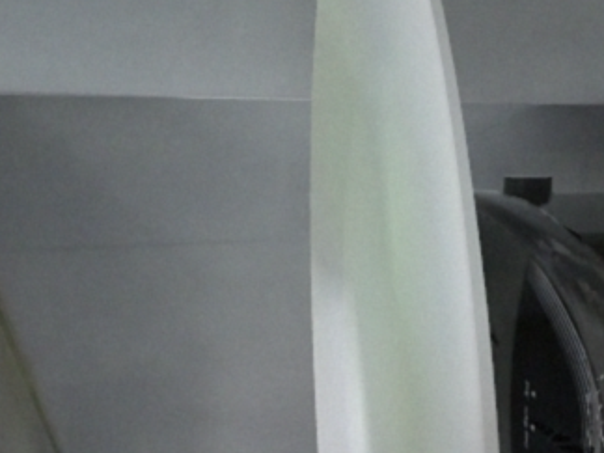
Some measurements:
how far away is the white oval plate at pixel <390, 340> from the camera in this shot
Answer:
20.3 cm
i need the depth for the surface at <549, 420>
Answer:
37.4 cm
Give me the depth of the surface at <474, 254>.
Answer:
9.4 cm
